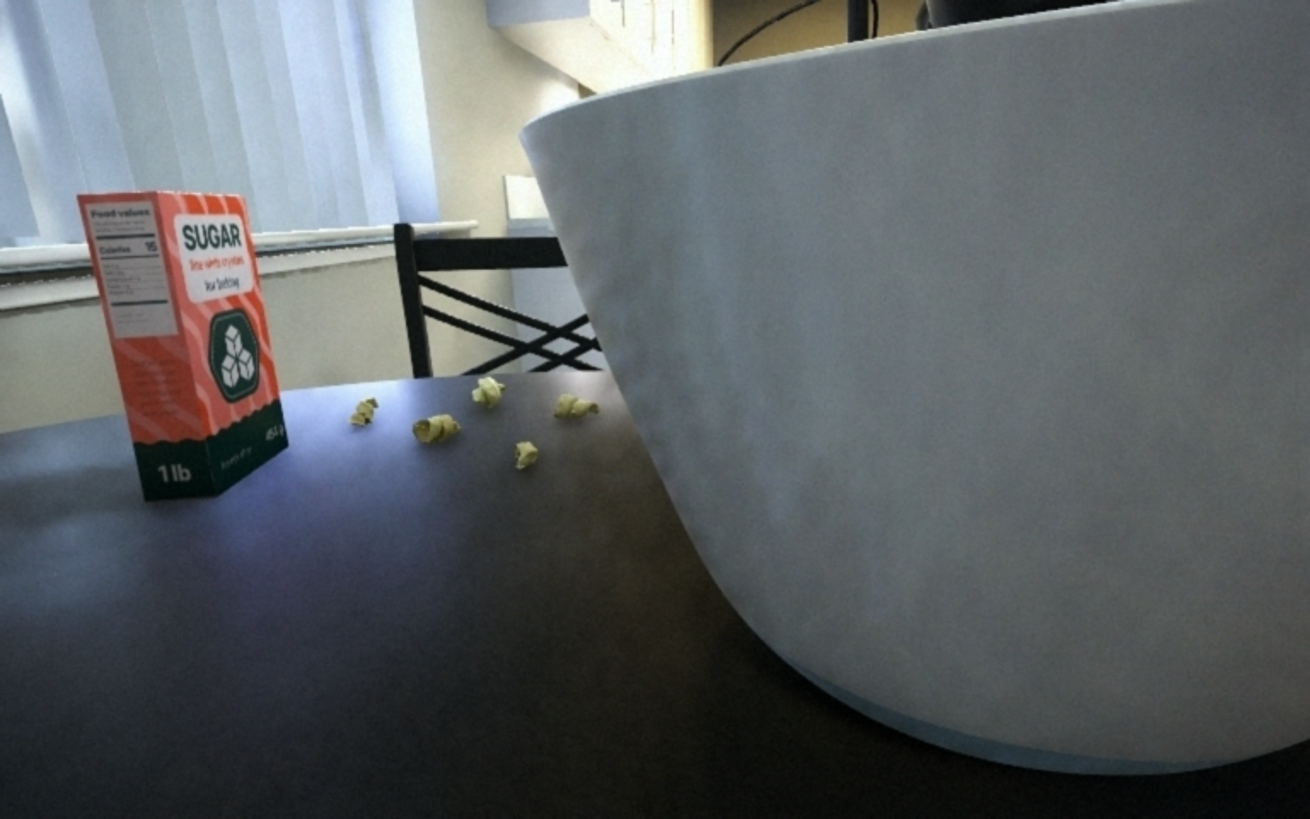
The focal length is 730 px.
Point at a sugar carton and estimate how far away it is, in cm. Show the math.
Pixel: (208, 417)
Endpoints: (159, 191), (214, 498)
Apparent size = √((214 − 159)² + (498 − 191)²) = 312 px
True size ≈ 16.5 cm
Depth = focal length × true size / apparent size = 730 × 16.5 / 312 = 38.6 cm
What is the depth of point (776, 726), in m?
0.205
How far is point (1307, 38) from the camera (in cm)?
7.2
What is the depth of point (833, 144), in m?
0.099
